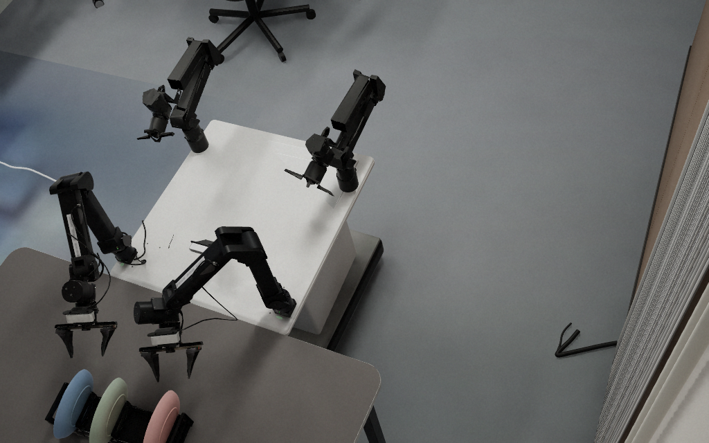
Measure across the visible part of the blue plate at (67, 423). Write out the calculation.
Actual span: about 19.4 cm
Opposite edges: (58, 438), (87, 370)
Apparent span = sqrt((87 - 58)^2 + (438 - 370)^2) = 74 px
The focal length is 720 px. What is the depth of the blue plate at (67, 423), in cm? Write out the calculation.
Depth = focal length * actual span / apparent span = 720 * 19.4 / 74 = 188.8 cm
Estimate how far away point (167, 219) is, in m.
2.480
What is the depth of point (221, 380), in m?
2.114
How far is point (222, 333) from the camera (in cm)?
220.1
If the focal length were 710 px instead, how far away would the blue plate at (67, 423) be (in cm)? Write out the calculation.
Depth = focal length * actual span / apparent span = 710 * 19.4 / 74 = 186.1 cm
